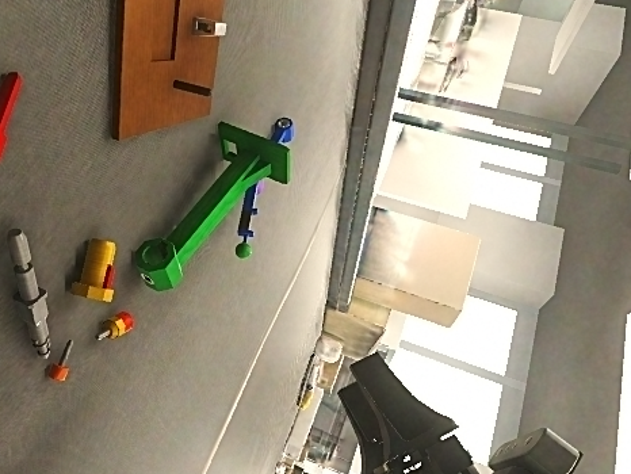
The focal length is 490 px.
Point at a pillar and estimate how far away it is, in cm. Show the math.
Pixel: (252, 164)
Edges: (165, 289), (263, 137)
Apparent size = √((263 - 165)² + (289 - 137)²) = 181 px
True size ≈ 16.8 cm
Depth = focal length · true size / apparent size = 490 · 16.8 / 181 = 45.5 cm
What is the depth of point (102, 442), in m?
0.46
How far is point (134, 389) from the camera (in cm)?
48.9
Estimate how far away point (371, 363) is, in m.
0.36
